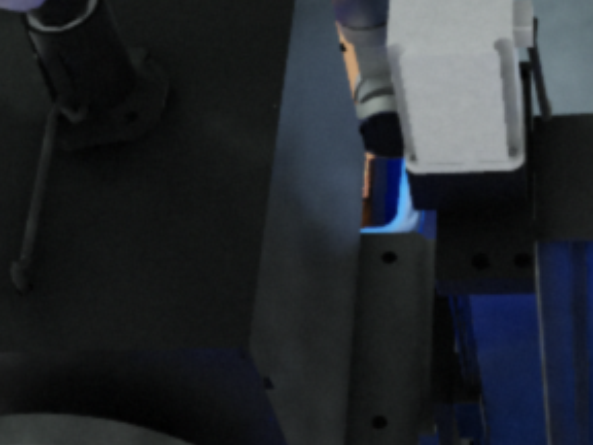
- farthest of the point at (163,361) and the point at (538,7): the point at (538,7)
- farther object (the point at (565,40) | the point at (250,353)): the point at (565,40)
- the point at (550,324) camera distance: 0.707 m
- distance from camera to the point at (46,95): 0.656 m
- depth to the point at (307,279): 0.680 m
